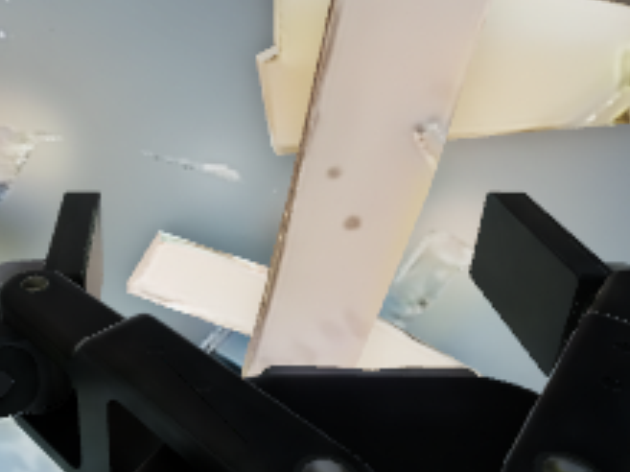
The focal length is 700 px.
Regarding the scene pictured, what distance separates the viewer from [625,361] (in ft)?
0.33

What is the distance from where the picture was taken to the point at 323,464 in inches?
3.03

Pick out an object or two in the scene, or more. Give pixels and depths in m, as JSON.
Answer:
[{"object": "long narrow lath", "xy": [222, 292], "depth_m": 0.385}, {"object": "pinkish board", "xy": [366, 171], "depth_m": 0.355}]

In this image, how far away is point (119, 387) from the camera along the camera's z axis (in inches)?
3.39

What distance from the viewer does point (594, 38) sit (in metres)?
0.36

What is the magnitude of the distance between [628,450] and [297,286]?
0.29 meters

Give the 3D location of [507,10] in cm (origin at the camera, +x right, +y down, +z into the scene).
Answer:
(8.1, -10.3, 34.4)

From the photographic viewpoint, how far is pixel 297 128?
34.8 centimetres

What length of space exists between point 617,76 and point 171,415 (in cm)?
34.5

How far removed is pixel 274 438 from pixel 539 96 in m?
0.32

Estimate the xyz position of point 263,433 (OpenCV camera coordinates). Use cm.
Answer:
(-0.7, 2.2, 8.0)

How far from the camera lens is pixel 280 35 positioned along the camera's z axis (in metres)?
0.32

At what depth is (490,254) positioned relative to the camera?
167 millimetres

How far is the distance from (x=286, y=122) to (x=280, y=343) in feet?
0.41

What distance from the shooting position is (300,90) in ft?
1.11
